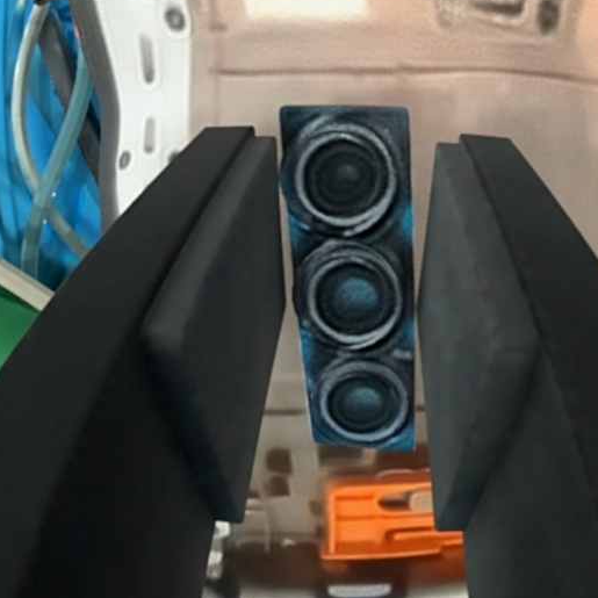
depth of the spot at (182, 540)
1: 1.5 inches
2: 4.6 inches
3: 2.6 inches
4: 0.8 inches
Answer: 1
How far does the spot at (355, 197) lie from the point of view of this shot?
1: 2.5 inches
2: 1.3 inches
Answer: 1
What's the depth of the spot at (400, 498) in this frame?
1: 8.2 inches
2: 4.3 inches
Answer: 2
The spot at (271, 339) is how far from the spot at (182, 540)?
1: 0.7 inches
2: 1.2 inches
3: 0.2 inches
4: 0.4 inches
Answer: 2
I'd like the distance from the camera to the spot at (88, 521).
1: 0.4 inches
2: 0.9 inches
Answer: 2
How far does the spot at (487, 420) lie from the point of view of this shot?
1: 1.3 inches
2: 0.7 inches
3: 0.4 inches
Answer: 1
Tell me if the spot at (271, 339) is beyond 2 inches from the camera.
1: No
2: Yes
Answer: 2
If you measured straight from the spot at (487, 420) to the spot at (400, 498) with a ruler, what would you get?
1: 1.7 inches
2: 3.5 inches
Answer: 2
